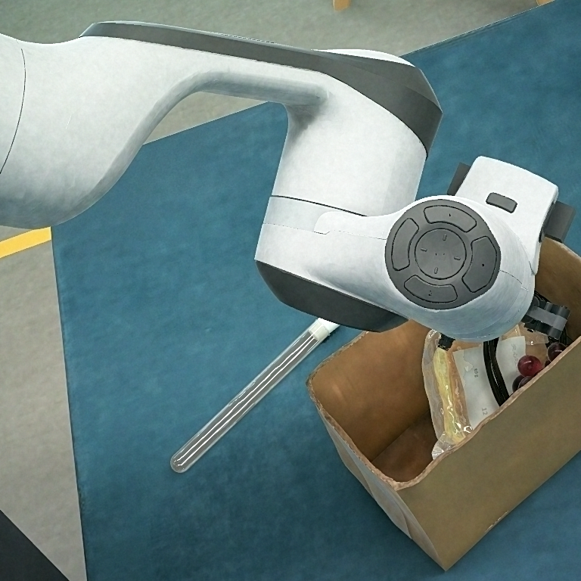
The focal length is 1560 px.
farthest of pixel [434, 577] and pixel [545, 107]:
pixel [545, 107]
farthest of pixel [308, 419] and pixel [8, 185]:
pixel [308, 419]
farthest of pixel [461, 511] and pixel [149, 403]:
pixel [149, 403]
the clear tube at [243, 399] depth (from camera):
1.43 meters
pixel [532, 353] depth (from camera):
1.38 meters
